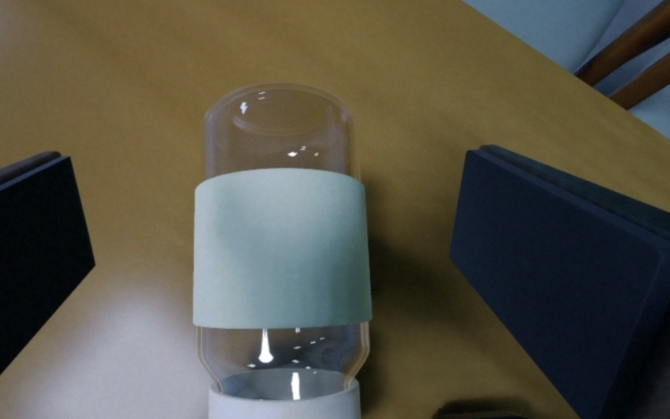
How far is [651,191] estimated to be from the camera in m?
0.261

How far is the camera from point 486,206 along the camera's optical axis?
3.42 inches

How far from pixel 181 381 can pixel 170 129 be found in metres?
0.145

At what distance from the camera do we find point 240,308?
0.467 ft

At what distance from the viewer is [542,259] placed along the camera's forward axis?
2.72 inches

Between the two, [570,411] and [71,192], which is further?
[570,411]

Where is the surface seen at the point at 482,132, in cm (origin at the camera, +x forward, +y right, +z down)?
(25.6, 8.8, -4.6)

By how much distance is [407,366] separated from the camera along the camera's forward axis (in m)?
0.221

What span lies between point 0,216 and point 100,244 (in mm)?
173

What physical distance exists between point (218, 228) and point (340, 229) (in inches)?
1.90

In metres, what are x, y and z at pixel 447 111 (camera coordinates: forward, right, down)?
(0.256, 0.067, -0.060)

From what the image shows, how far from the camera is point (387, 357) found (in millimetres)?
221

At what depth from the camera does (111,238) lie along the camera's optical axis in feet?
0.705

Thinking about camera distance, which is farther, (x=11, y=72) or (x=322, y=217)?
(x=11, y=72)

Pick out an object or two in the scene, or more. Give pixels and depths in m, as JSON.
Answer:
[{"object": "clear bottle", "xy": [263, 247], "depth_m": 0.145}]

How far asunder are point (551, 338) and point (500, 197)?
0.027m

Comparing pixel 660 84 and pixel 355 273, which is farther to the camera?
pixel 660 84

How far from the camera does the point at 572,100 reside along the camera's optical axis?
10.52 inches
